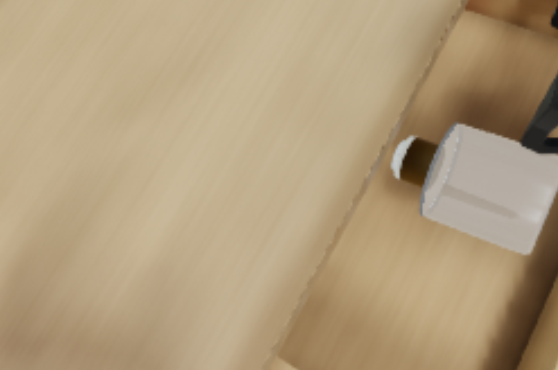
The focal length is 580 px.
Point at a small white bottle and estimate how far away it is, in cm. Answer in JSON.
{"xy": [507, 195], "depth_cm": 35.1}
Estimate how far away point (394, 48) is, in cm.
36.1
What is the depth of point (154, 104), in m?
0.396
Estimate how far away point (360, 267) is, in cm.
42.6
